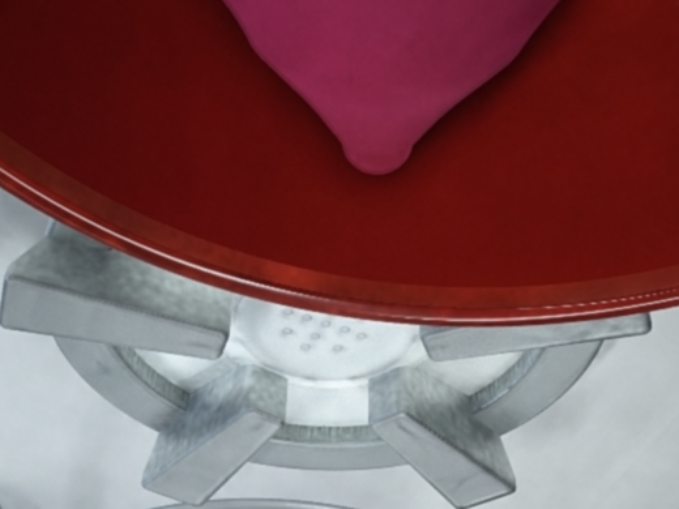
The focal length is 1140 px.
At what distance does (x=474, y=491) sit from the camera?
290 mm

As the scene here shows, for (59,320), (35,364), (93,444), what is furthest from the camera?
(93,444)

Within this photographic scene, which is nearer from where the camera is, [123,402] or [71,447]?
[123,402]

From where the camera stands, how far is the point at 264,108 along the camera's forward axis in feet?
0.52

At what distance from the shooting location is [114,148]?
14.5 cm

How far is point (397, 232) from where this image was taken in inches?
6.19

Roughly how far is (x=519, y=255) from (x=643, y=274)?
17 mm

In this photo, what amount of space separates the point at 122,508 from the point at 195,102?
0.732ft

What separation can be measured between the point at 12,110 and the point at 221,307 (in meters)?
0.12

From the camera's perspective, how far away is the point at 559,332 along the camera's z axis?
241 mm

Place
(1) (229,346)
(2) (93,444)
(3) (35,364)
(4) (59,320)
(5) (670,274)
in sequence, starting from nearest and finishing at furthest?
(5) (670,274)
(4) (59,320)
(1) (229,346)
(3) (35,364)
(2) (93,444)

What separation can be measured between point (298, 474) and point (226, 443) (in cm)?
6.2

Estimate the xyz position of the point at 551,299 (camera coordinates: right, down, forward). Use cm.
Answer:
(2.9, 0.6, 15.3)

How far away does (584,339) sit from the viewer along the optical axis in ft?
0.80

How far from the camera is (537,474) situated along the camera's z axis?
1.082ft

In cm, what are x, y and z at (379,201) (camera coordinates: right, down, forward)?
(0.6, -0.7, 15.9)

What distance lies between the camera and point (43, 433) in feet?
1.04

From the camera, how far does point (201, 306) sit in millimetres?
245

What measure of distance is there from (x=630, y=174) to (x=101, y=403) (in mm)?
190

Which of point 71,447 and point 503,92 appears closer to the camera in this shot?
point 503,92

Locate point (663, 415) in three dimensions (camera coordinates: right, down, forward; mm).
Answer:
(88, 44, 307)

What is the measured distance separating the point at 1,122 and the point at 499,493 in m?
0.19

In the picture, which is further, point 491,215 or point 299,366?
point 299,366
